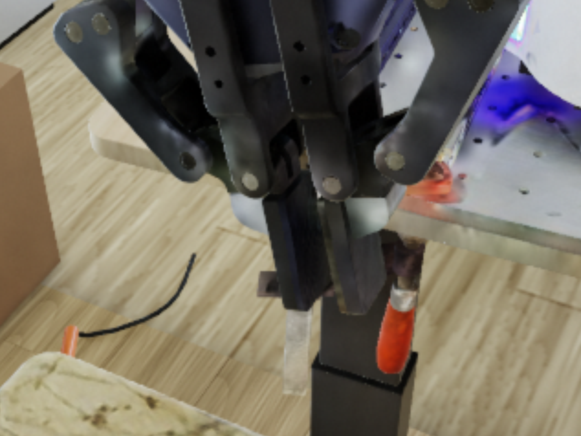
Is point (x=460, y=297) out past 1000 millimetres from the camera? yes
What depth would a depth sensor at the camera report for point (x=6, y=424) (mm)? The range from the camera to point (x=6, y=424) is 552 millimetres.
From this vantage point, how far off is point (x=459, y=140) (mm)? The camera is separated from point (x=459, y=140) by 692 millimetres.
please estimate depth for point (x=112, y=246)
Measure in mm. The depth at point (x=112, y=246) is 2025 millimetres.
